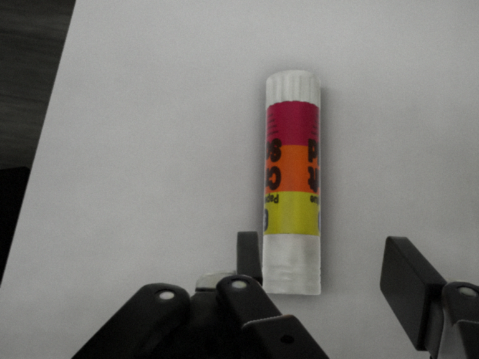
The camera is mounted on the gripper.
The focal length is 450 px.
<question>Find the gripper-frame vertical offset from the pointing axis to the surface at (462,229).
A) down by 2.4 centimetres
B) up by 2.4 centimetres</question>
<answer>A)</answer>
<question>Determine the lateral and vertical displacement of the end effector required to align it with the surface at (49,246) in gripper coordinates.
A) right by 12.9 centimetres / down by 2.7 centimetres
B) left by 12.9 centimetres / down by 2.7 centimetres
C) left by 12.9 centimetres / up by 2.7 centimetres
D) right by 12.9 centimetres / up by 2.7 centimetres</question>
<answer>B)</answer>
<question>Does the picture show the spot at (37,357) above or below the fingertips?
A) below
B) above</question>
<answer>A)</answer>
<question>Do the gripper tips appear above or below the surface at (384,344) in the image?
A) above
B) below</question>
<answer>A)</answer>
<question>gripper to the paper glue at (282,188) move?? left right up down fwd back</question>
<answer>Left by 0.7 centimetres / up by 0.7 centimetres / forward by 6.2 centimetres.</answer>
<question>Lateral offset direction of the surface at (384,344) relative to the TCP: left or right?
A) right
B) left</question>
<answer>A)</answer>
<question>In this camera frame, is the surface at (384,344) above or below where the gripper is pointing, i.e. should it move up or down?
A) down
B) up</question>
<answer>A)</answer>
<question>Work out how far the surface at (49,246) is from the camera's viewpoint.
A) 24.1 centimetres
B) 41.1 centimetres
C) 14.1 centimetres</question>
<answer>A)</answer>
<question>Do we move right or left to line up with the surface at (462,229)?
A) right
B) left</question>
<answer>A)</answer>
